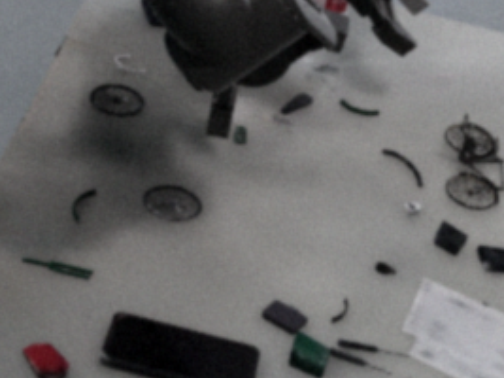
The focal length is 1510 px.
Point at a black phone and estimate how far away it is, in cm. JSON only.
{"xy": [197, 356], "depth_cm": 155.1}
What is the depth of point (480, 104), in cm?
212.6
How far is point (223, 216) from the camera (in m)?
1.771
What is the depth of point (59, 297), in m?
1.588
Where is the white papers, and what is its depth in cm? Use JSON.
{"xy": [497, 360], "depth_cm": 168.3}
